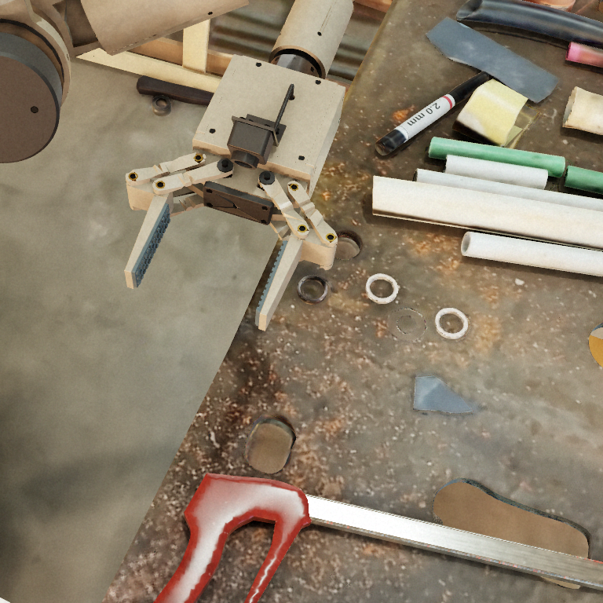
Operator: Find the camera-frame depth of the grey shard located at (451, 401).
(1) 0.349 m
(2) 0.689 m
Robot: (2)
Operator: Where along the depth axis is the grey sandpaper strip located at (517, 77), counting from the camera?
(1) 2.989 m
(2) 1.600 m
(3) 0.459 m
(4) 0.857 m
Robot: (4)
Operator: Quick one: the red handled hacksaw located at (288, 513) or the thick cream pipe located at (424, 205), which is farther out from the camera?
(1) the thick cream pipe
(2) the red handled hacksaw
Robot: (1)
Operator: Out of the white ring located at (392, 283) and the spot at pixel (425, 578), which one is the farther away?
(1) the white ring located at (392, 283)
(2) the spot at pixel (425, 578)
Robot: (1)
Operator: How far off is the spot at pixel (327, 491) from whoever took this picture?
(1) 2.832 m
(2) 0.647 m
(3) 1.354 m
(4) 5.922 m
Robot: (2)
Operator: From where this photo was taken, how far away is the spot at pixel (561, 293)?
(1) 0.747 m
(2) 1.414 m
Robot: (1)
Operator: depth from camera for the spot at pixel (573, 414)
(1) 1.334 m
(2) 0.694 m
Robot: (2)
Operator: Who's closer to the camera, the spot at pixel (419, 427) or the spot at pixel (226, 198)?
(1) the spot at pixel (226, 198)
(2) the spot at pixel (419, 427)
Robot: (1)
